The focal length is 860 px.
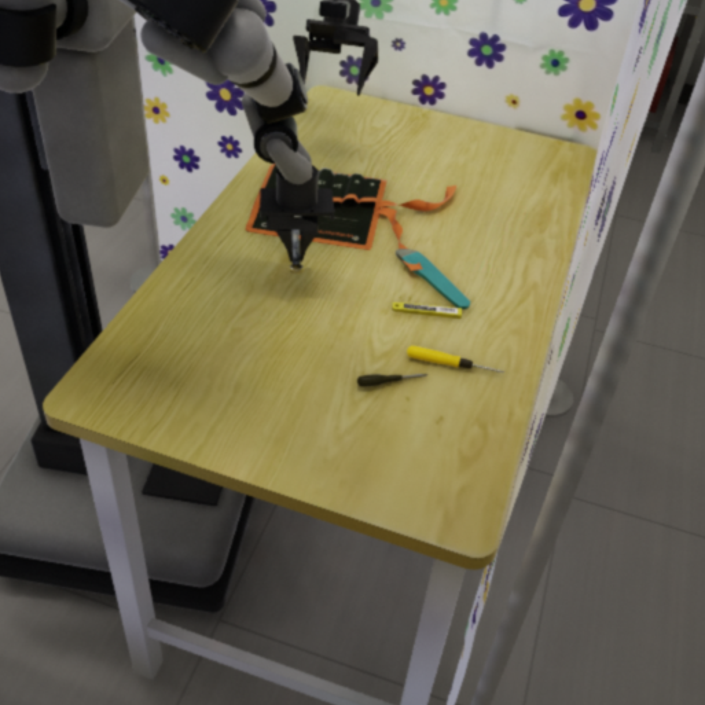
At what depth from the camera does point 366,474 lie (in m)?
1.046

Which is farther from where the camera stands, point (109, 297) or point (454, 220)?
point (109, 297)

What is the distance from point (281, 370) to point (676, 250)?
1.912 meters

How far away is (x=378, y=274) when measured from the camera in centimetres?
132.4

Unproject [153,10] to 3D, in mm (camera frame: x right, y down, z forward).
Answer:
(-181, -311, 769)

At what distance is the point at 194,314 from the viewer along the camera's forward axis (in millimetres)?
1232

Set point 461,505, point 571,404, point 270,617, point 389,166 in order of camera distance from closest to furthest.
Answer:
point 461,505 → point 389,166 → point 270,617 → point 571,404

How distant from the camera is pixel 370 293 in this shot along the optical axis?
1.289 m

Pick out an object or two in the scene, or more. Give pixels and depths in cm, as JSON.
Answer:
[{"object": "yellow screwdriver", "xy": [445, 359], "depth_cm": 117.9}]

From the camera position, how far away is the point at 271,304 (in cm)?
125.7

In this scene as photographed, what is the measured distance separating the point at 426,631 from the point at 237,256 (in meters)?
0.619

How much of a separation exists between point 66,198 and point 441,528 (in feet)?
2.287

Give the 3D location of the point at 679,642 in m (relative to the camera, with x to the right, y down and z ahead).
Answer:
(0.655, 0.580, 1.724)

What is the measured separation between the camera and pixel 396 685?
1.627 metres

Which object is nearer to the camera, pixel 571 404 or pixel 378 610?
pixel 378 610

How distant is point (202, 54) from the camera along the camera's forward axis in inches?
33.04

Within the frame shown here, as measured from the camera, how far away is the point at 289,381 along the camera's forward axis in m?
1.149

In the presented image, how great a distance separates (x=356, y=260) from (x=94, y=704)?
936mm
